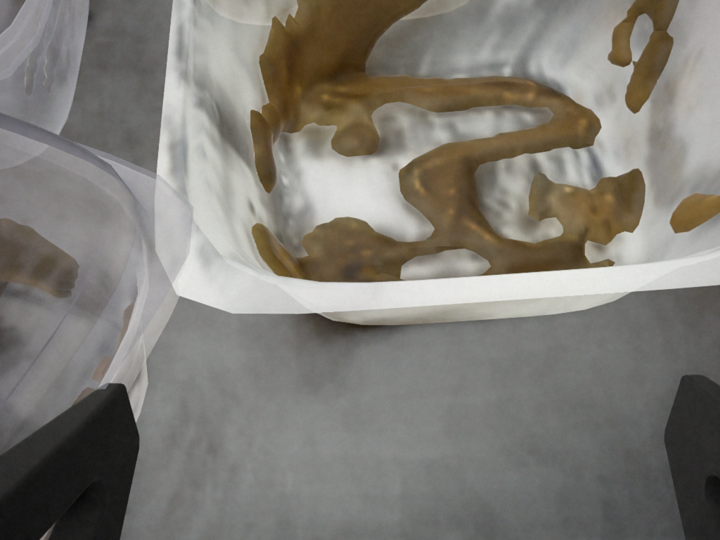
Q1. Measure how far point (241, 353) and point (358, 273) are from each other. [cm]
A1. 3.5 centimeters

Q2. How much farther off is point (120, 112) than point (393, 403)? [cm]
A2. 4.5 centimeters

Q3. From the camera, how far is point (478, 493)? [cm]
A3. 15.6 centimeters

Q4. What distance is there between point (478, 493) and point (193, 432)? [cm]
A4. 6.6 centimeters

Q5. What's the distance to point (193, 432) from the camera position? [cm]
A5. 16.5 centimeters

